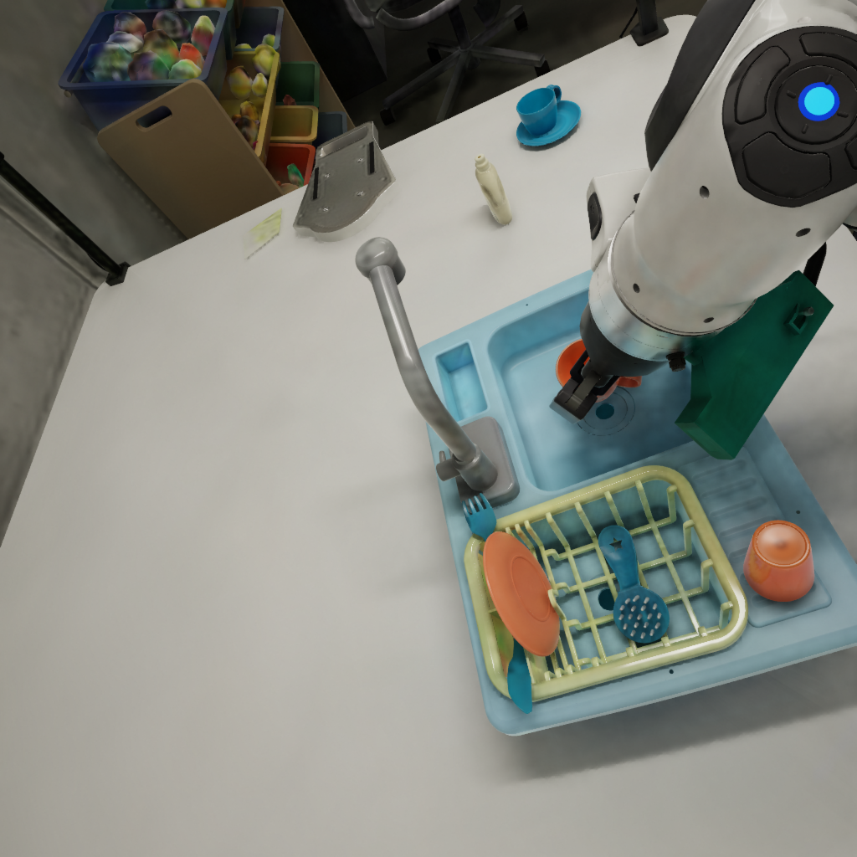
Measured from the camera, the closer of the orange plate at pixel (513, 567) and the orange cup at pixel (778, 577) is the orange cup.
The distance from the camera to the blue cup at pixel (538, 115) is eighty-seven centimetres.
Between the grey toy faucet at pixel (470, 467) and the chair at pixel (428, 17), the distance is two hundred nine centimetres.
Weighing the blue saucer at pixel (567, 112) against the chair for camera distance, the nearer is the blue saucer.
